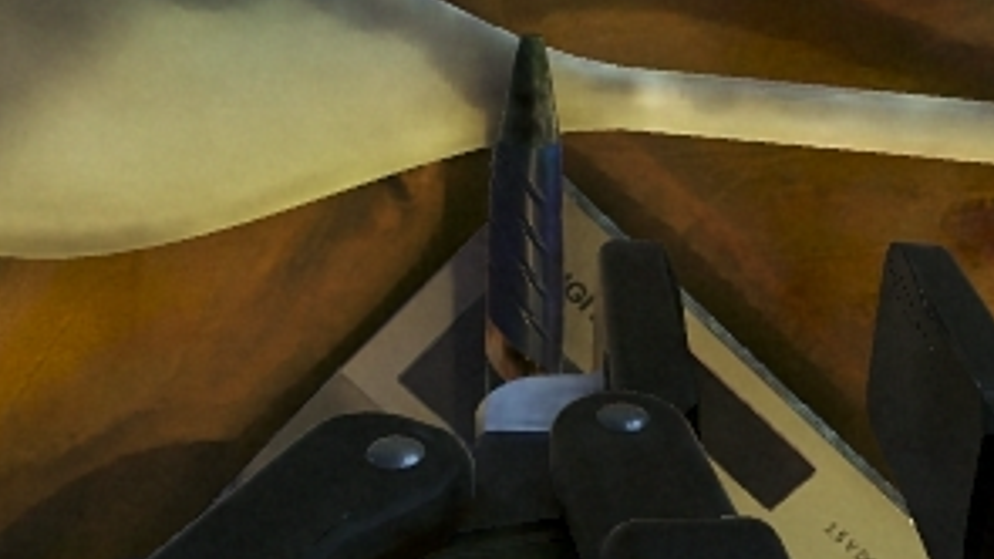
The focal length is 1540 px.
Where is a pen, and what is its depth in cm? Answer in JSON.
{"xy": [517, 281], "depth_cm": 21.9}
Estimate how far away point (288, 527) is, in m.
0.108
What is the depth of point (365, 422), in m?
0.122
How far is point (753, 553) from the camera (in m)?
0.098
